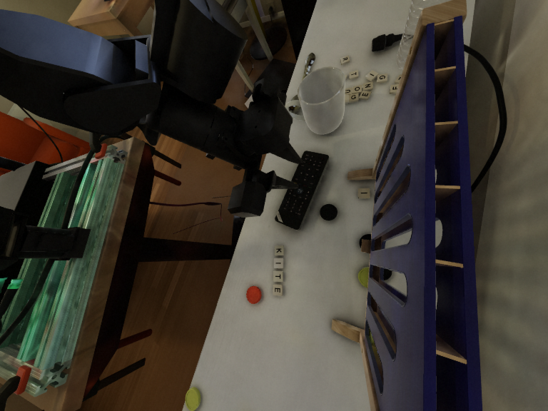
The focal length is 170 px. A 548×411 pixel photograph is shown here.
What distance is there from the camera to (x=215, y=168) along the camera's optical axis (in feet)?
4.44

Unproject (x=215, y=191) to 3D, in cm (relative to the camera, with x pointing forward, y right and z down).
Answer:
(129.0, -44.0, -10.4)

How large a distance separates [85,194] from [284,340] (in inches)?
22.71

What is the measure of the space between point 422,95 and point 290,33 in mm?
1375

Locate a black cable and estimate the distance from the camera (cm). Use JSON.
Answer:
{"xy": [491, 71], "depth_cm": 26.4}

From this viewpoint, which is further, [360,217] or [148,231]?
[148,231]

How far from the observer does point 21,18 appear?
0.12 m

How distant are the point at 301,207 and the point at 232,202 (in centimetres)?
14.8

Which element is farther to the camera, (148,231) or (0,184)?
(148,231)

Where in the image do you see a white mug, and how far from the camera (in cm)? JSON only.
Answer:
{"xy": [328, 81], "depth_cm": 33.5}

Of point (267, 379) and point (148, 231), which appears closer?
point (267, 379)

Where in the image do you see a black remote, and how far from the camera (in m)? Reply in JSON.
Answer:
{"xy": [310, 164], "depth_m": 0.350}

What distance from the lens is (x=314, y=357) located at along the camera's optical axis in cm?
28.3

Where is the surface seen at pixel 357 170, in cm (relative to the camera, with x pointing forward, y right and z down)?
(32.4, 15.7, -6.5)

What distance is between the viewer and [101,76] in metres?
0.13

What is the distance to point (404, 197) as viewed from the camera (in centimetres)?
11.4

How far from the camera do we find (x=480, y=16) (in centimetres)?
51.4

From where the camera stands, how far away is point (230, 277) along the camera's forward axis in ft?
1.23

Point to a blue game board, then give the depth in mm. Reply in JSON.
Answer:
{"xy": [420, 357], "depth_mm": 71}

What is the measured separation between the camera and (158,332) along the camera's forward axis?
3.769 ft

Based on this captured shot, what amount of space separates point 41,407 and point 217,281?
0.76m
